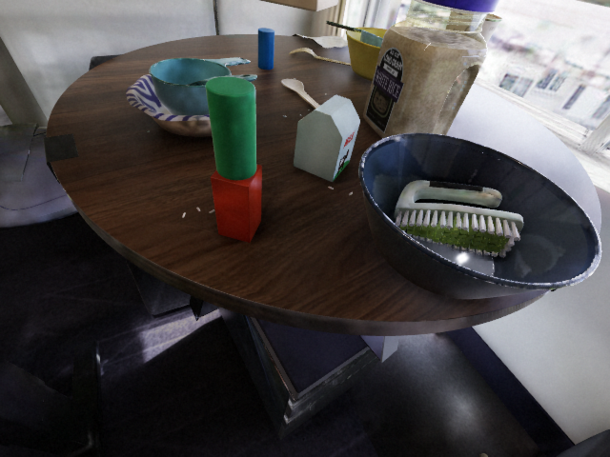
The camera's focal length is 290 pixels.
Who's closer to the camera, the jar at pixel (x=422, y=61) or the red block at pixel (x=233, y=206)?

the red block

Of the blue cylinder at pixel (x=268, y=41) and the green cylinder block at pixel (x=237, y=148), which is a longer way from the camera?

the blue cylinder

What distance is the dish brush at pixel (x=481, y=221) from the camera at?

24.0 centimetres

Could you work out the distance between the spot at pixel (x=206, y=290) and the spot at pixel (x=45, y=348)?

140.4 centimetres

